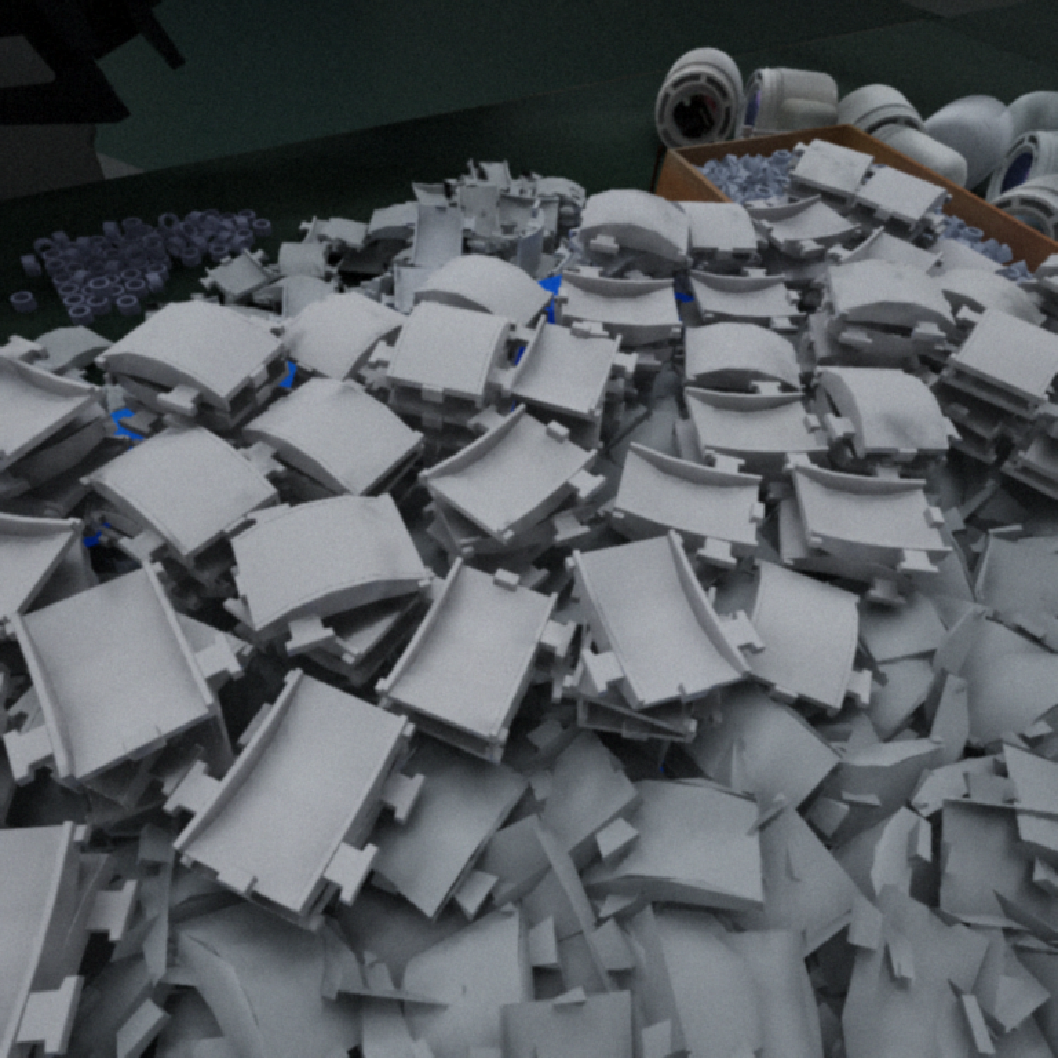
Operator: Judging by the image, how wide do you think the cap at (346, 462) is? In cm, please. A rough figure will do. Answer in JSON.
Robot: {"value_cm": 3}
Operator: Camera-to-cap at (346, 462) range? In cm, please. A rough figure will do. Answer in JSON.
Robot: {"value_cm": 14}
